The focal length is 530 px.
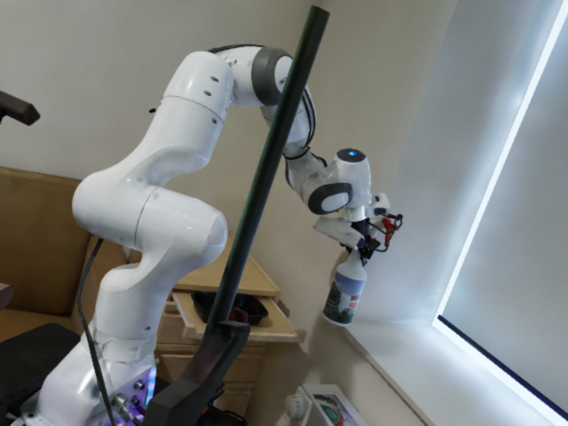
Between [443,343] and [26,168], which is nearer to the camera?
[443,343]

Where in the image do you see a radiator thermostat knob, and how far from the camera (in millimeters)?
(294, 411), 1454 millimeters

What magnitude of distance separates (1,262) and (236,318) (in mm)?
1409

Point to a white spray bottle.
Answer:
(345, 297)

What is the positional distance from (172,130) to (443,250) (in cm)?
111.6

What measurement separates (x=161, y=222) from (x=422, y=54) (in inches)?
39.38

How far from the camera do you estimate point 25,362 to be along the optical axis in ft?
3.444

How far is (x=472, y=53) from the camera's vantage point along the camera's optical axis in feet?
4.857

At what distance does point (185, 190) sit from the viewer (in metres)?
2.127

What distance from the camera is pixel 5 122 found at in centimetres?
179.3

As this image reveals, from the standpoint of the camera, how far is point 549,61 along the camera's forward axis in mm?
1557

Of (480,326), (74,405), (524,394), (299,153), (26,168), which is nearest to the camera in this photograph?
(74,405)

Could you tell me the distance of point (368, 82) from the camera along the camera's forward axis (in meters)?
1.703

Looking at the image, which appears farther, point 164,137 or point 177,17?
point 177,17

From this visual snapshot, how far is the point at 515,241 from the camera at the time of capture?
5.104 ft

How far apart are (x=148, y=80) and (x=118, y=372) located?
1.320 metres

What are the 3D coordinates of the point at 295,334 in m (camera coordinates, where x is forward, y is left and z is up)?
(1.610, -0.033, -0.366)

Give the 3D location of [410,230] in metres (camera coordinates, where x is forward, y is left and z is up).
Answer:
(1.608, -0.381, -0.052)

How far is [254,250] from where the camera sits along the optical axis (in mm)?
2247
